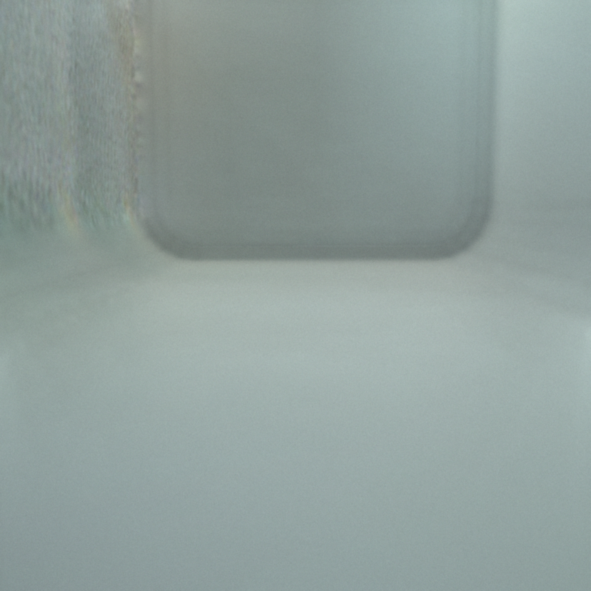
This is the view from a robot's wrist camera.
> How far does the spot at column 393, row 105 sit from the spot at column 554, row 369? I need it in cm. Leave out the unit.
24.7
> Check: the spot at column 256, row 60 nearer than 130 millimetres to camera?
nope
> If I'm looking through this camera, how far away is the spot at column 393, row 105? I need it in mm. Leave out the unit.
335
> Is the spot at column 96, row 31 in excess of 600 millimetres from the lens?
nope
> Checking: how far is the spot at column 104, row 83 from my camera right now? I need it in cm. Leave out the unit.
28.0
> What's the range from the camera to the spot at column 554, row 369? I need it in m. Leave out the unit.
0.111
